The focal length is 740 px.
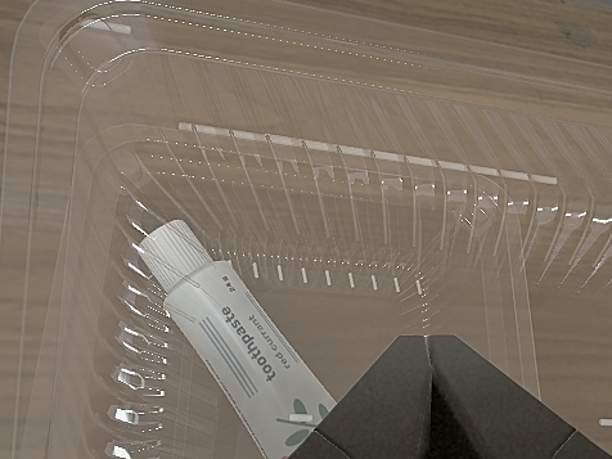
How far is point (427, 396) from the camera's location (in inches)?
3.27

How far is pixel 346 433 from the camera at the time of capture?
0.073 meters

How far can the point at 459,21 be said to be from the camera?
33.0 centimetres

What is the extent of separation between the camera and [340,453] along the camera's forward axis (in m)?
0.069

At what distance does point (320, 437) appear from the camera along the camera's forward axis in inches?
2.84

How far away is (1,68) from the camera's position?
0.269m

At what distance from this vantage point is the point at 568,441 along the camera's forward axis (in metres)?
0.069

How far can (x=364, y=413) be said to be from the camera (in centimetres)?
7.7
